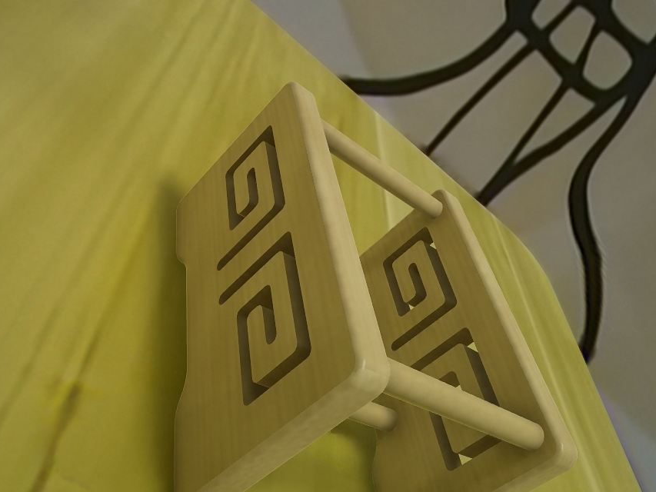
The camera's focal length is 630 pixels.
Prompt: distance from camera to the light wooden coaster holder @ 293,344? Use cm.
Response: Around 13.1 centimetres.

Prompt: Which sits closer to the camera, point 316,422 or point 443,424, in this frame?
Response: Point 316,422.

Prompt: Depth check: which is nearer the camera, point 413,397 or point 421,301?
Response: Point 413,397.

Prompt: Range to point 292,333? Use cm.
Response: Around 13.3 centimetres.

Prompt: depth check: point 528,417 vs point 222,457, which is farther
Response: Point 528,417.

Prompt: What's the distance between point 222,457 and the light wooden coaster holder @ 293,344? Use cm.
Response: Around 2.8 centimetres.

